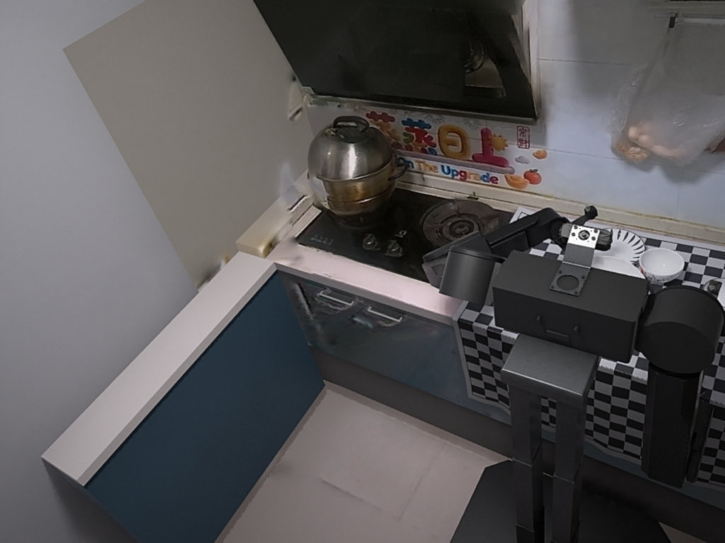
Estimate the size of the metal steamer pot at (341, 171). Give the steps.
True size ≈ 35.4 cm
Edges: (322, 128), (382, 208)
Size in the image = √((382 - 322)² + (208 - 128)²) = 100 px
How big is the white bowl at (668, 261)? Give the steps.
True size ≈ 11.8 cm
Edges: (639, 265), (683, 265)
Size in the image = 683 - 639 = 44 px
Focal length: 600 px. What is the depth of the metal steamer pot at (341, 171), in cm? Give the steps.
Distance from the camera = focal length × true size / size in the image = 600 × 35.4 / 100 = 212.4 cm
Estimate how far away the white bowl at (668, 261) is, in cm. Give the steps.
Distance from the camera = focal length × true size / size in the image = 600 × 11.8 / 44 = 160.9 cm
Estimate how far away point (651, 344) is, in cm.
105.1
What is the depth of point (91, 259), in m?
1.742
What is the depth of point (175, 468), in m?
2.002
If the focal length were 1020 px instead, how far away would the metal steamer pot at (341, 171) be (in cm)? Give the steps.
Distance from the camera = focal length × true size / size in the image = 1020 × 35.4 / 100 = 361.1 cm
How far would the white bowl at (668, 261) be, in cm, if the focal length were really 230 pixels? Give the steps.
Distance from the camera = focal length × true size / size in the image = 230 × 11.8 / 44 = 61.7 cm
